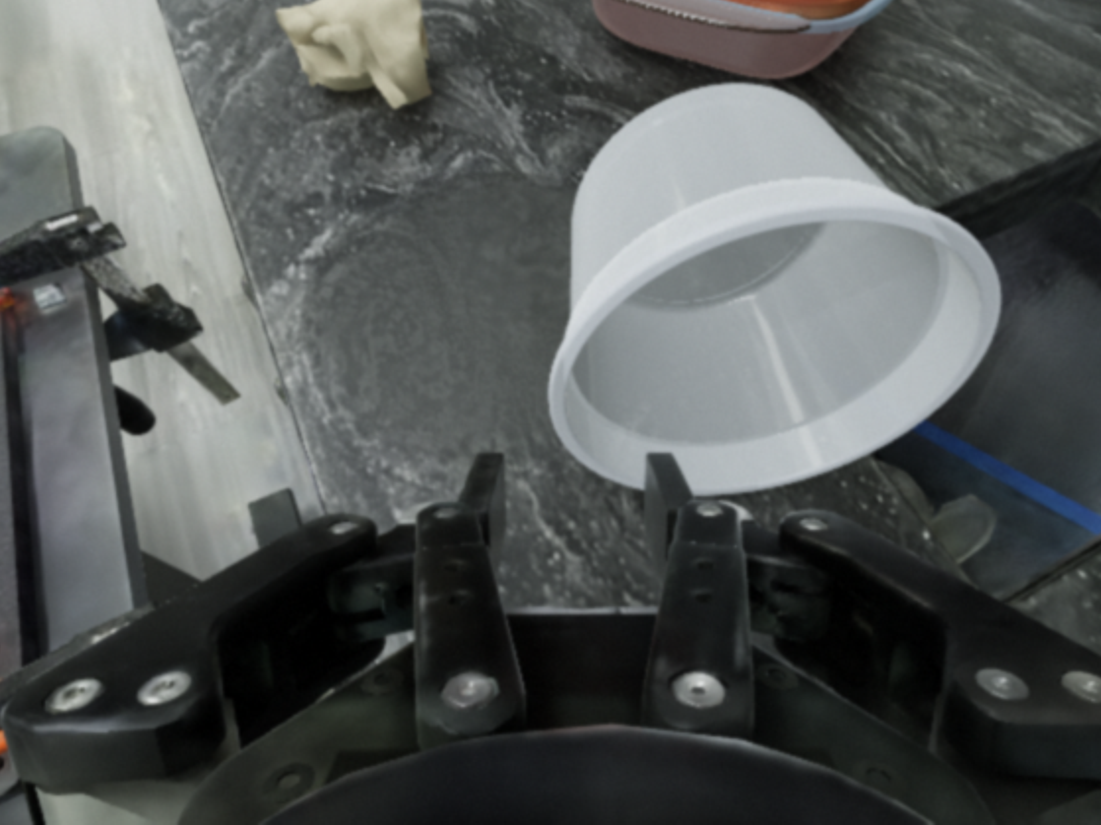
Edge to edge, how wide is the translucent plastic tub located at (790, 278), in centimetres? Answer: 12.4 cm.
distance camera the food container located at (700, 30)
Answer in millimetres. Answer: 311 mm.
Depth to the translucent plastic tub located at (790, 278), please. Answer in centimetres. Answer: 24.1 cm.
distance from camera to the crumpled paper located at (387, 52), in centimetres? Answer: 29.9 cm.
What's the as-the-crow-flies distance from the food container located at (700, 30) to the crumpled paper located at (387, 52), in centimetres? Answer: 15.0 cm.
